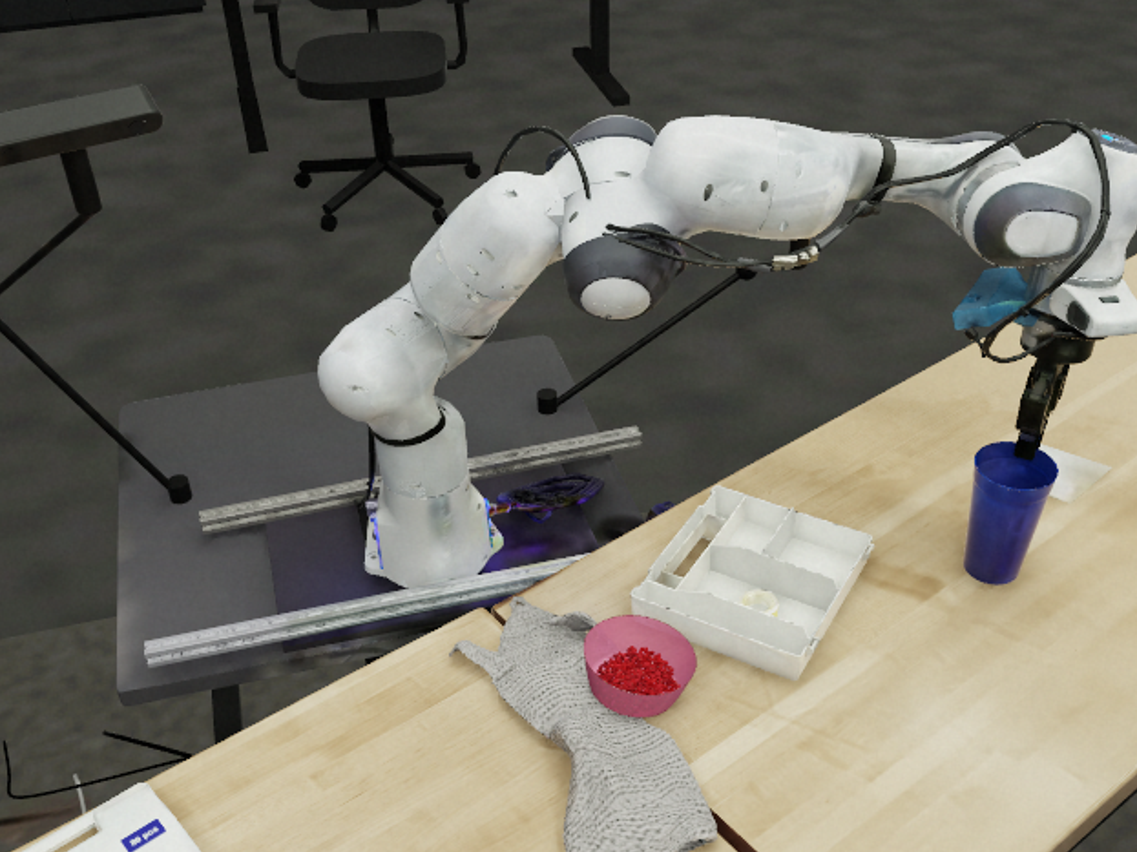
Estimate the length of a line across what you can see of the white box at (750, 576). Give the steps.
True size ≈ 20.9 cm
Edges: (667, 545), (837, 610)
Apparent size = √((837 - 667)² + (610 - 545)²) = 182 px
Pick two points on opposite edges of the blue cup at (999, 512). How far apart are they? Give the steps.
True size ≈ 7.5 cm
Edges: (969, 509), (1039, 517)
Apparent size = √((1039 - 969)² + (517 - 509)²) = 70 px
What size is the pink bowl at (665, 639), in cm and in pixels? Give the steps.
True size ≈ 11.8 cm
Edges: (585, 666), (697, 666)
Apparent size = 697 - 585 = 112 px
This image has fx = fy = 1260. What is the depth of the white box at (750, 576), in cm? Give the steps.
Distance = focal length × true size / apparent size = 1260 × 20.9 / 182 = 144.7 cm
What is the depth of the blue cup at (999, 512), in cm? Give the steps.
Distance = focal length × true size / apparent size = 1260 × 7.5 / 70 = 135.0 cm
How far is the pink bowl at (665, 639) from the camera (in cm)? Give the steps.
Distance = focal length × true size / apparent size = 1260 × 11.8 / 112 = 132.8 cm
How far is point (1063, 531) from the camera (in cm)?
152.9
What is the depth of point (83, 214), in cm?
126.6
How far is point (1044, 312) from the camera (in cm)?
129.8
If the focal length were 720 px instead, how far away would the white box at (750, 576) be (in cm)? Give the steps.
Distance = focal length × true size / apparent size = 720 × 20.9 / 182 = 82.7 cm
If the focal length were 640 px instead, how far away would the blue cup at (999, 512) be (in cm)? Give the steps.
Distance = focal length × true size / apparent size = 640 × 7.5 / 70 = 68.6 cm
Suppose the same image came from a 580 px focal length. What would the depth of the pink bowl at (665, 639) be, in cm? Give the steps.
Distance = focal length × true size / apparent size = 580 × 11.8 / 112 = 61.1 cm
